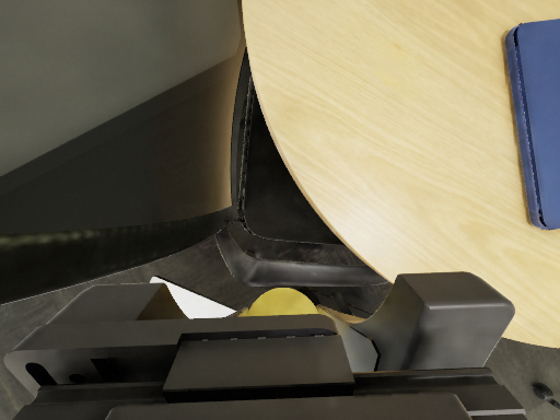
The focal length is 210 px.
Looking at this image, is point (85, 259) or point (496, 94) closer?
point (85, 259)

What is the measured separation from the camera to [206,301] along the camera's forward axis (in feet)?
0.71

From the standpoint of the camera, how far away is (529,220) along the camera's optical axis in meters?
0.27

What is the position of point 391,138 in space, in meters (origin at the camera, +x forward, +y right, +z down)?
(0.260, 0.139, -0.090)

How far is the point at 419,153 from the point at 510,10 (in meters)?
0.22

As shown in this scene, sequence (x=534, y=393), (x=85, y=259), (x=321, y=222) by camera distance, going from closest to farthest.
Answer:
(x=85, y=259) < (x=321, y=222) < (x=534, y=393)

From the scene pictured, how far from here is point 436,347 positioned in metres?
0.05

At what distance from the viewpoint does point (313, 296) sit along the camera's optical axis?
844mm

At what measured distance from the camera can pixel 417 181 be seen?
10.25 inches

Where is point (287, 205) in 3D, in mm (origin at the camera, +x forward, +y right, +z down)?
(514, 18, -12)

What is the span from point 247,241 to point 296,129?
0.78 m

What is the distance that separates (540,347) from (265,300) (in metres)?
1.63

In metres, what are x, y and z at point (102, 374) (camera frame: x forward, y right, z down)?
(0.039, -0.034, 0.031)

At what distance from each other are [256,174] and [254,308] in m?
0.41

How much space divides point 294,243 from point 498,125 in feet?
2.58

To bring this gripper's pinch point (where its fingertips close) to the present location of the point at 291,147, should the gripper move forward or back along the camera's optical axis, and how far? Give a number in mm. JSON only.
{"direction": "forward", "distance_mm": 103}

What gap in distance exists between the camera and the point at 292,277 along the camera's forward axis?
0.34m

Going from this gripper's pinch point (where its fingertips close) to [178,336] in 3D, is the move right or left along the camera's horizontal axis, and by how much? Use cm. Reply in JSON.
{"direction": "left", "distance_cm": 1.9}

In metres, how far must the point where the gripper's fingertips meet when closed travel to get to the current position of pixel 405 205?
0.20

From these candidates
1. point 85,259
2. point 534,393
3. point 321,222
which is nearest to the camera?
point 85,259

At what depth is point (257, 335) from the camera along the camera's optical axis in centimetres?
3.8

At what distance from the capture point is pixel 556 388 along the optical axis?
1.00 m

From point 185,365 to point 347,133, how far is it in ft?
0.89

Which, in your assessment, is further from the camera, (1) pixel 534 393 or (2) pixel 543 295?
(1) pixel 534 393

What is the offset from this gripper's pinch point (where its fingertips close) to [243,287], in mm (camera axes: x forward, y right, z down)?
(816, -172, 285)

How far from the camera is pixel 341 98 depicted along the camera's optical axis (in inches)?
10.16
